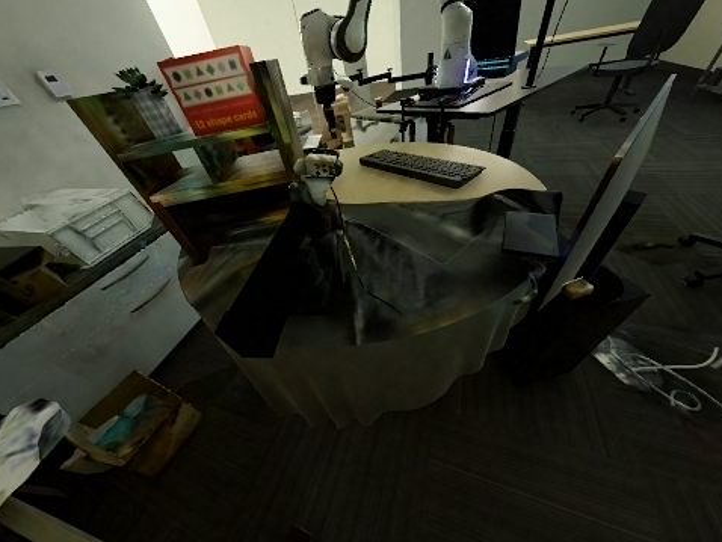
how much farther the wooden shelf near (203, 215) is than the dark flat square panel near (529, 230):
9.0 cm
the small potted plant near (154, 115) depth value:
47.4 cm
the open carton near (162, 418) to the spot at pixel (668, 325) dist:
210.7 cm
farther of the spot at pixel (408, 227) and the black keyboard near (429, 166):
The black keyboard near (429, 166)
the open carton near (162, 418) depth estimate:
91.8 cm
closer to camera (the spot at pixel (331, 124) vs the spot at pixel (668, 325)):
The spot at pixel (331, 124)
farthest of the spot at pixel (449, 520) and the spot at pixel (506, 278):
The spot at pixel (449, 520)
